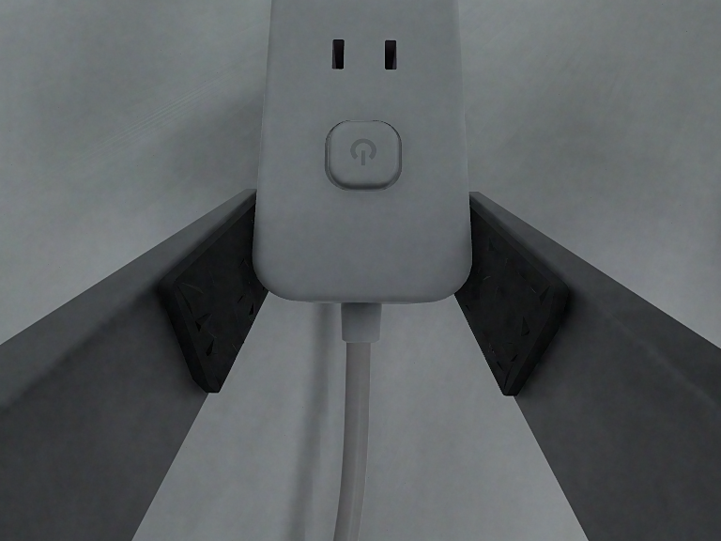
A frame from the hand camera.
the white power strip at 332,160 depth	0.060 m
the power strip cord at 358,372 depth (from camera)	0.071 m
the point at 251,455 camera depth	0.108 m
